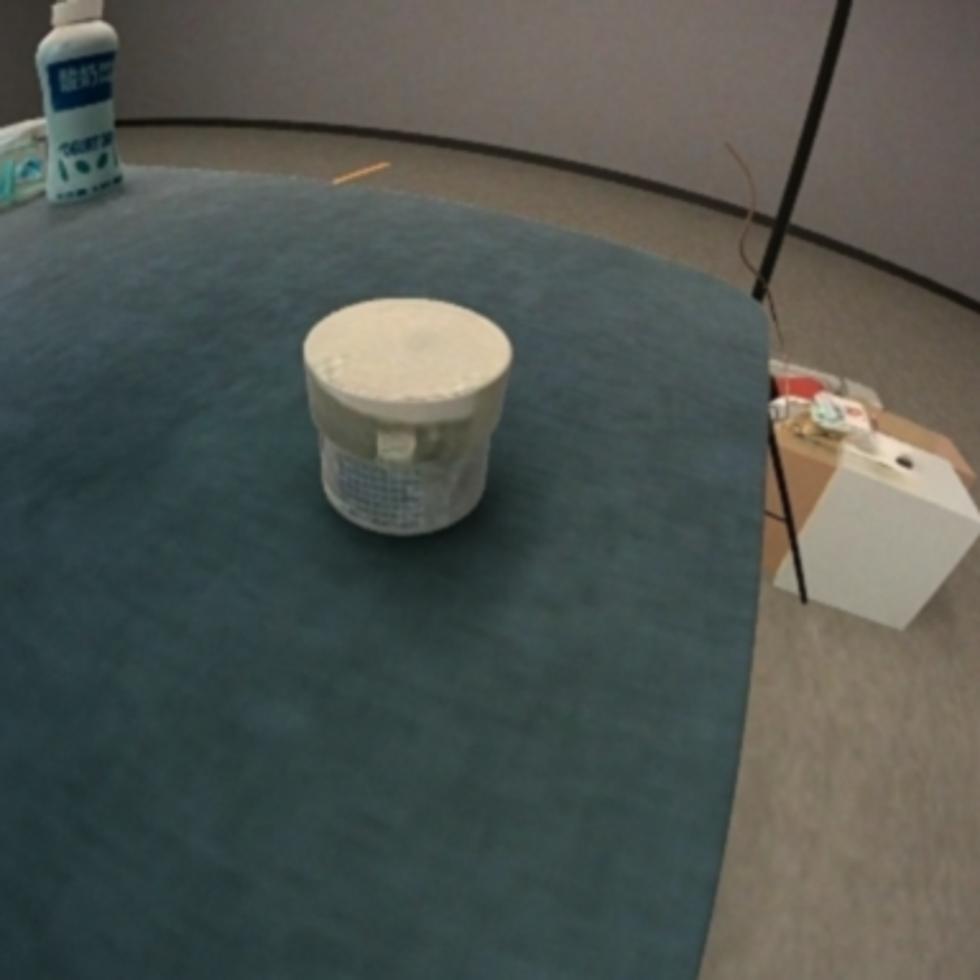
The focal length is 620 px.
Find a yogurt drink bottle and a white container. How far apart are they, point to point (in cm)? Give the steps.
Yogurt drink bottle: pixel (98, 167), depth ≈ 34.2 cm
White container: pixel (376, 509), depth ≈ 15.9 cm
Difference in the image plane ≈ 40.0 cm
Depth difference = 34.2 - 15.9 = 18.3 cm
Total distance = √(difference in the image plane² + depth difference²) = √(40.0² + 18.3²) = 44.0 cm
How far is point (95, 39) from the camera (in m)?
0.28
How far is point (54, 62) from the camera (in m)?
0.27
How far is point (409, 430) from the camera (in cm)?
13.8
